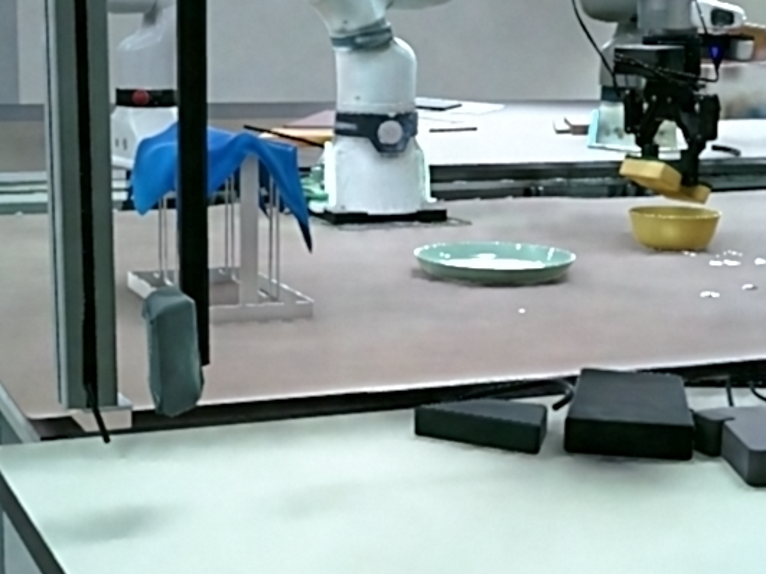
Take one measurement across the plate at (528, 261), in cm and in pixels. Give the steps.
Actual size ≈ 17.2 cm
Edges: (420, 263), (572, 263)
Apparent size = 572 - 420 = 152 px
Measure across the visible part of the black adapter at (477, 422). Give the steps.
Actual size ≈ 9.4 cm
Edges: (414, 416), (546, 429)
Apparent size = √((546 - 414)² + (429 - 416)²) = 133 px
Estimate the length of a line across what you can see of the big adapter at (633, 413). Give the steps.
Actual size ≈ 8.6 cm
Edges: (567, 409), (692, 418)
Apparent size = √((692 - 567)² + (418 - 409)²) = 125 px
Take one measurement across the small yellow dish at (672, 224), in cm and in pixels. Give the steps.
Actual size ≈ 10.5 cm
Edges: (631, 228), (715, 228)
Apparent size = 715 - 631 = 84 px
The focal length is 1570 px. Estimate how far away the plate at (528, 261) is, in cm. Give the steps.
Depth = focal length × actual size / apparent size = 1570 × 17.2 / 152 = 177.7 cm
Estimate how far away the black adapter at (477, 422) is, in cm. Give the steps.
Depth = focal length × actual size / apparent size = 1570 × 9.4 / 133 = 111.0 cm
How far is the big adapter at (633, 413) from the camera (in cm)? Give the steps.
Depth = focal length × actual size / apparent size = 1570 × 8.6 / 125 = 108.0 cm
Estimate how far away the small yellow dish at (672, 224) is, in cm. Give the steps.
Depth = focal length × actual size / apparent size = 1570 × 10.5 / 84 = 196.2 cm
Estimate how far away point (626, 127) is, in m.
2.05
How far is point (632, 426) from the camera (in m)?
1.06
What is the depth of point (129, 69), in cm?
297.3
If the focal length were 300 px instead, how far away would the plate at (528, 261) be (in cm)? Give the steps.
Depth = focal length × actual size / apparent size = 300 × 17.2 / 152 = 33.9 cm
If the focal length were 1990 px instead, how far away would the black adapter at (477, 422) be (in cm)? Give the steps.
Depth = focal length × actual size / apparent size = 1990 × 9.4 / 133 = 140.6 cm
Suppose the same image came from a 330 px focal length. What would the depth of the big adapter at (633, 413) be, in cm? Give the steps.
Depth = focal length × actual size / apparent size = 330 × 8.6 / 125 = 22.7 cm
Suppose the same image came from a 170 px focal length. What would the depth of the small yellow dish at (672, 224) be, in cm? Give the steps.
Depth = focal length × actual size / apparent size = 170 × 10.5 / 84 = 21.2 cm
